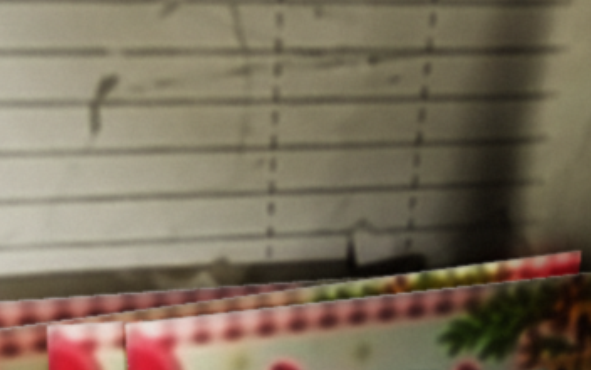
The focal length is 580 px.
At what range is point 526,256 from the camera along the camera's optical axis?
0.505 feet

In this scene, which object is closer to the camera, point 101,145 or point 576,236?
point 101,145

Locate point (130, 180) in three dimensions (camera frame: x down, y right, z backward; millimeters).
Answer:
(-1, -35, -116)

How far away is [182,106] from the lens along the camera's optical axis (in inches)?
4.58

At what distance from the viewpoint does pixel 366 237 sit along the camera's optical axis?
0.454 ft

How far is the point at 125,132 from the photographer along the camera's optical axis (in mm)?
114

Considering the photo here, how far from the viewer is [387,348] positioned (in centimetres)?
13.8

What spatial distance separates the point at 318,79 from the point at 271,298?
48 mm

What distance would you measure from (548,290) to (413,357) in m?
0.034

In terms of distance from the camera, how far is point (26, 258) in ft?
0.370

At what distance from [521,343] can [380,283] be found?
38 millimetres

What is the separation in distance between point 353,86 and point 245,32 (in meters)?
0.026

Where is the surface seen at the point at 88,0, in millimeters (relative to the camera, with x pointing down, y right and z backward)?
(-35, -40, -105)

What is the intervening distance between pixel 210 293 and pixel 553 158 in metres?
0.085

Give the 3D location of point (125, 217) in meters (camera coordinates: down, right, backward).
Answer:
(0.007, -0.036, -0.118)

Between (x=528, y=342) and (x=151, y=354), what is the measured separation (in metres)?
0.088

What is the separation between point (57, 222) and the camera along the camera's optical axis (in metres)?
0.113

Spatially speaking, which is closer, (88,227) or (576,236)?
(88,227)

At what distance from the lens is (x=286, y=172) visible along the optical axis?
0.128 metres

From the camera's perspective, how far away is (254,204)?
0.127 m
